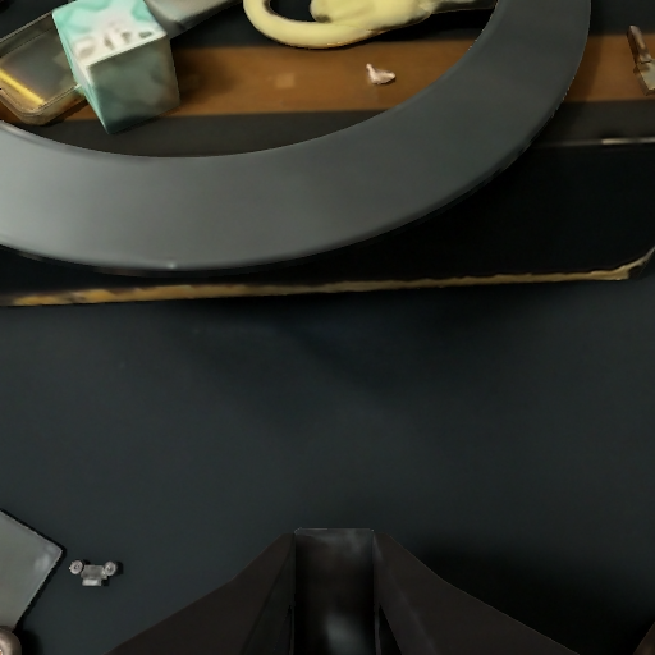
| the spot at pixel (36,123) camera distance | 0.148 meters. |
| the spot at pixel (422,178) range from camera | 0.131 meters. |
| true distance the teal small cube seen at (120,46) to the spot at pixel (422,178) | 0.076 meters. |
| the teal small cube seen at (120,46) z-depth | 0.134 meters. |
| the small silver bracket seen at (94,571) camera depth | 0.165 meters. |
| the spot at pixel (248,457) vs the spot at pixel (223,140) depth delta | 0.029 meters. |
